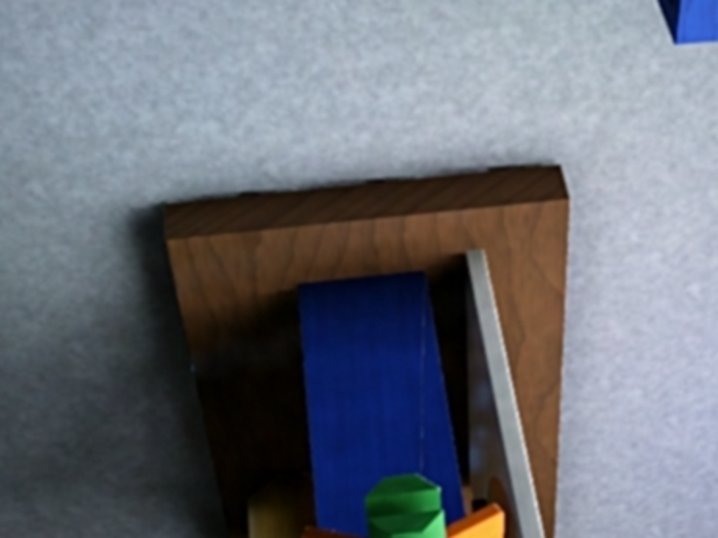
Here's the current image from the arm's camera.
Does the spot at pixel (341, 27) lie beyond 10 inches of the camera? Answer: yes
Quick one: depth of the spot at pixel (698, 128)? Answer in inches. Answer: Approximately 12.9 inches.
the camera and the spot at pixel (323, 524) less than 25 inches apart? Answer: yes
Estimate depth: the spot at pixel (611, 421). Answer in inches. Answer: About 15.6 inches from the camera.
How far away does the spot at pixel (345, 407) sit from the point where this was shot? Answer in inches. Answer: Roughly 12.0 inches.
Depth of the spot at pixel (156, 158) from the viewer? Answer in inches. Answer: Roughly 12.7 inches.
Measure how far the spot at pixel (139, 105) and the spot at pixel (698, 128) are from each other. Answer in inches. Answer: Best guess: 4.7 inches.
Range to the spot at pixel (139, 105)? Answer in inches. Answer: It's 12.3 inches away.
